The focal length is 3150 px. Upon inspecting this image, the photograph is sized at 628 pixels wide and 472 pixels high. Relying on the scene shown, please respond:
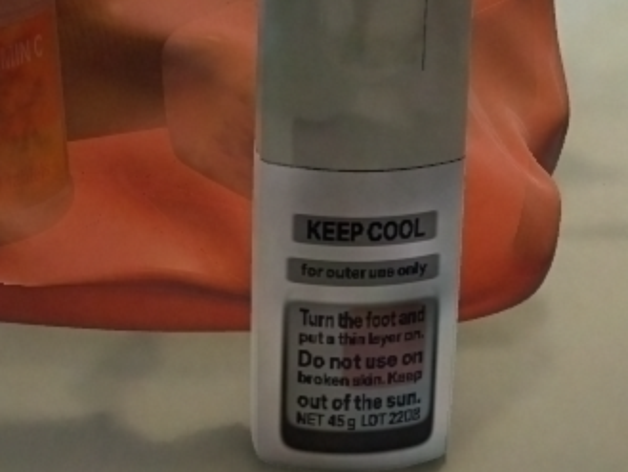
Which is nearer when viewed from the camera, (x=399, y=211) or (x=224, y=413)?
(x=399, y=211)

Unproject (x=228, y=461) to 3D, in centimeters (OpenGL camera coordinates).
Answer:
(-1.9, -5.1, -71.4)

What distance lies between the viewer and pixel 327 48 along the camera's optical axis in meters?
0.67

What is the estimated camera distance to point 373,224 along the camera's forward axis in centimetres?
68.5

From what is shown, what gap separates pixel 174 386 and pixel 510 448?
0.273 ft

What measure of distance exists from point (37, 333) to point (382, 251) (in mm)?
122

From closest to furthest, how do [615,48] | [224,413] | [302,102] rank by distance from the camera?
[302,102]
[224,413]
[615,48]

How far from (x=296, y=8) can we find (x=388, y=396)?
0.09 meters

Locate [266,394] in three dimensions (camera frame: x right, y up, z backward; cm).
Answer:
(-1.1, -3.5, -70.4)

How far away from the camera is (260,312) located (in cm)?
69.8

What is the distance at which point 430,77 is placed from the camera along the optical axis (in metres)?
0.68

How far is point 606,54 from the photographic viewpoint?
980 mm

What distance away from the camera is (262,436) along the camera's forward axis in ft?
2.33

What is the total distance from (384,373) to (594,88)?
0.27 metres

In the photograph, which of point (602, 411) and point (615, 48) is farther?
point (615, 48)

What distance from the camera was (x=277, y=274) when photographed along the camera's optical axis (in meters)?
0.69

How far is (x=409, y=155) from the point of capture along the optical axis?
68.1 cm
